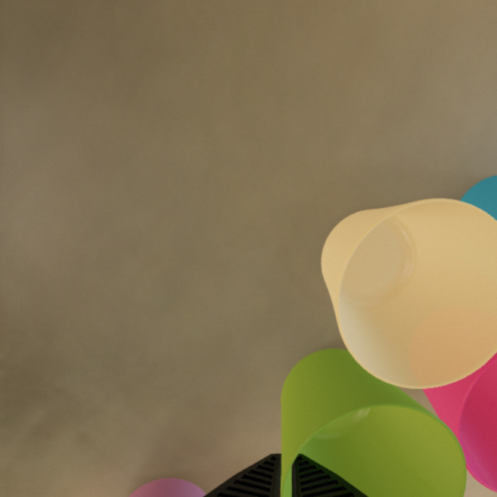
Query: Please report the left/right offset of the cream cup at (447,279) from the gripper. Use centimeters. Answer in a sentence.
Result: The side offset from the fingertips to the cream cup at (447,279) works out to 8.2 cm right.
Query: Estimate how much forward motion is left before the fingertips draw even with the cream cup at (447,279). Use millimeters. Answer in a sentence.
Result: The forward offset of the cream cup at (447,279) from the gripper's fingertips along the tool axis is 44 mm.
